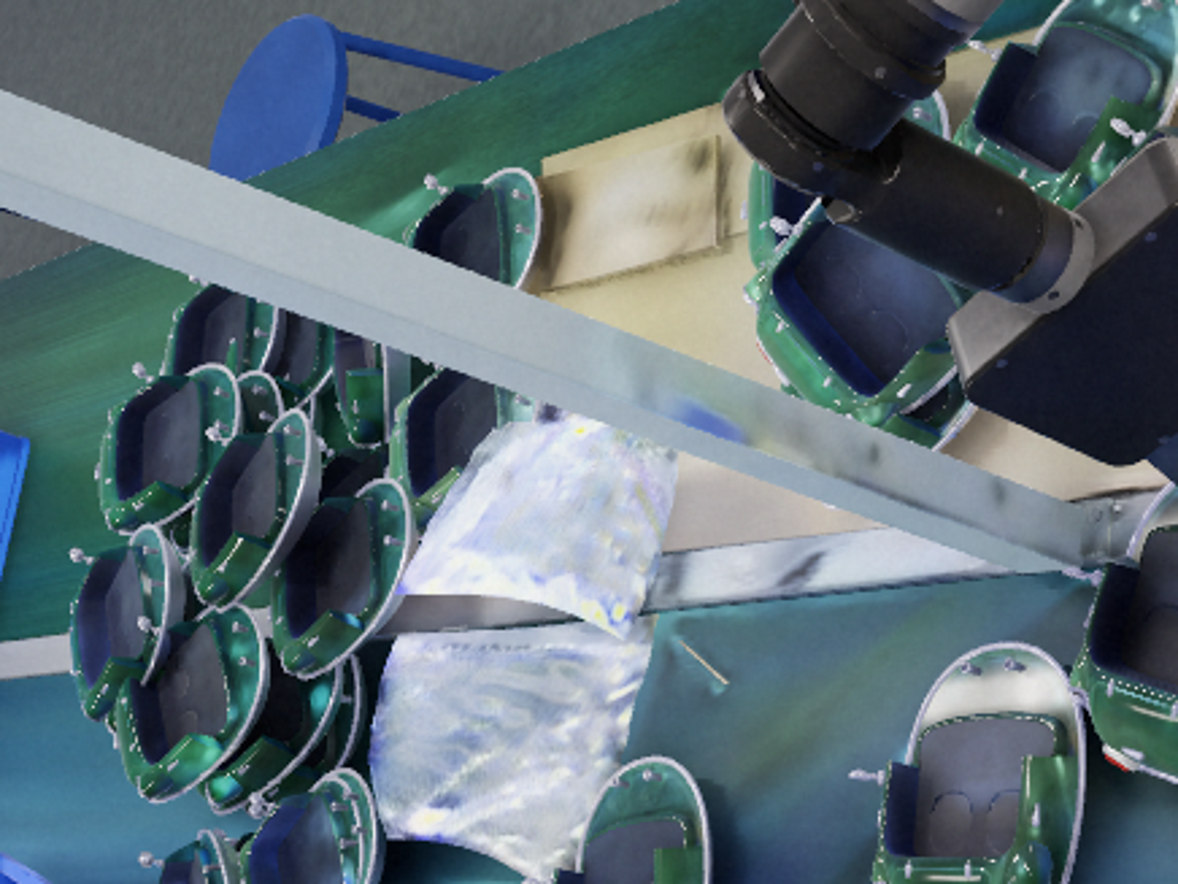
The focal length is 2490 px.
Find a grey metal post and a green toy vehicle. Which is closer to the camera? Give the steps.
Grey metal post: pixel (709, 401), depth ≈ 132.0 cm
Green toy vehicle: pixel (152, 731), depth ≈ 206.1 cm
Comparison: 132.0 < 206.1
Answer: grey metal post
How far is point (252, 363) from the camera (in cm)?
229.2
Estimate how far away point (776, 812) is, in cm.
164.1
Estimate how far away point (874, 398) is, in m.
1.549
